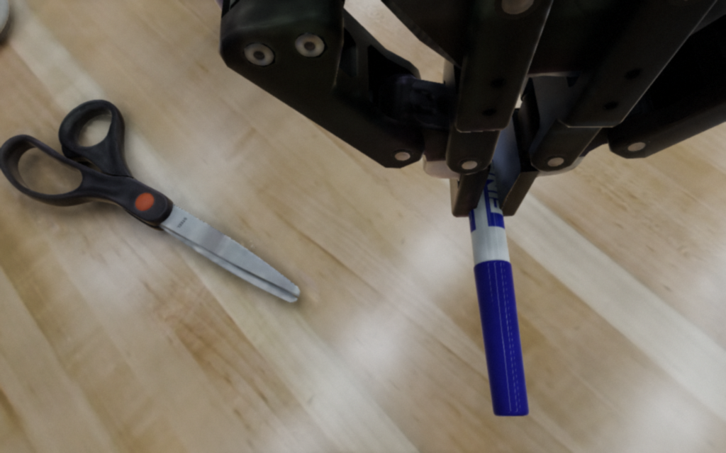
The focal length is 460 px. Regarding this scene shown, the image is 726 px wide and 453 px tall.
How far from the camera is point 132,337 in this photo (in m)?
0.24

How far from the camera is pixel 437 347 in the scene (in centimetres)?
22.0

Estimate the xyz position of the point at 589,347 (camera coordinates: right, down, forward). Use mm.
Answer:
(106, 56, 214)

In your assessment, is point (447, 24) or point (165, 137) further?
point (165, 137)

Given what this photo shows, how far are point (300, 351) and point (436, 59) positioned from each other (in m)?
0.19

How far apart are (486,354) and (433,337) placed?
0.08 meters

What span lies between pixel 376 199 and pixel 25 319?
198mm

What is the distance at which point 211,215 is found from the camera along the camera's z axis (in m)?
0.26

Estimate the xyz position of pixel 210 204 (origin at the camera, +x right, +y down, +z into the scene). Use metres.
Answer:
(-0.086, -0.013, 0.260)

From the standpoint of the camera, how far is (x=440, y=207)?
0.25 m

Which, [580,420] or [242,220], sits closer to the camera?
[580,420]

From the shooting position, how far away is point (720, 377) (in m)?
0.20

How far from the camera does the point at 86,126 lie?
0.29 metres

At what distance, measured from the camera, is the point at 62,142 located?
271mm

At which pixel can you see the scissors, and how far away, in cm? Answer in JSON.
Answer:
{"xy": [230, 253], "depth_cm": 23.8}

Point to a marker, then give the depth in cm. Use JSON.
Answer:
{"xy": [486, 218], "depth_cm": 15.3}

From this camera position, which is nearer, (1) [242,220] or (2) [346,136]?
(2) [346,136]

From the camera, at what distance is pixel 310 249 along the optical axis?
24.4 centimetres

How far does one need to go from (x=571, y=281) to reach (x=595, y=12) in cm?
17.1
